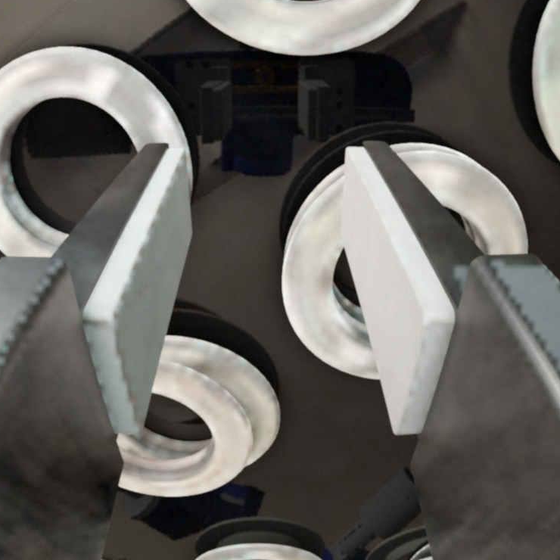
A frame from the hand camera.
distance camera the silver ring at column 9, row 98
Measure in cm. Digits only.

10.2

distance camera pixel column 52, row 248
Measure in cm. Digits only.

12.4

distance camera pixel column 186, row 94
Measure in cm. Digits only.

11.4

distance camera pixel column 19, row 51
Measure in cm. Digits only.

10.5

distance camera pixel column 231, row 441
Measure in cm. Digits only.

14.7

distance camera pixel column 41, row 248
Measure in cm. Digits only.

12.3

